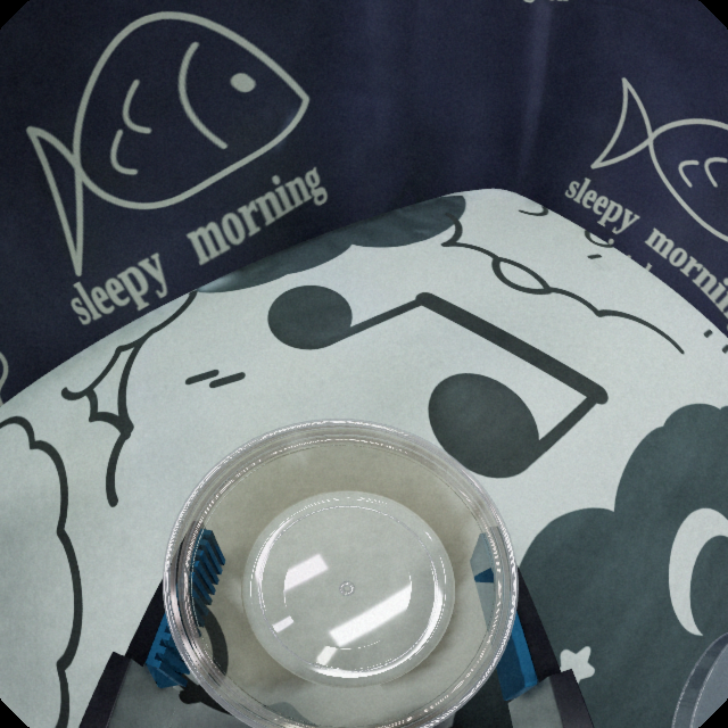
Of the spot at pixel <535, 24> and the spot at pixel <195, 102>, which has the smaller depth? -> the spot at pixel <195, 102>
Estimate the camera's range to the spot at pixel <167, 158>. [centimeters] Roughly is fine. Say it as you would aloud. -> seventeen centimetres
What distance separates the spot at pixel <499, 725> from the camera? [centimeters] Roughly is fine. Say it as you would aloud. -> eight centimetres
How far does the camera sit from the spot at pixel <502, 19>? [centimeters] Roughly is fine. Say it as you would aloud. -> twenty-two centimetres
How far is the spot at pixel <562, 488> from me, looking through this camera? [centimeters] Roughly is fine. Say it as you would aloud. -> fifteen centimetres
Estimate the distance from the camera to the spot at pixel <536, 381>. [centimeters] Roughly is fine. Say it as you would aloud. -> nineteen centimetres
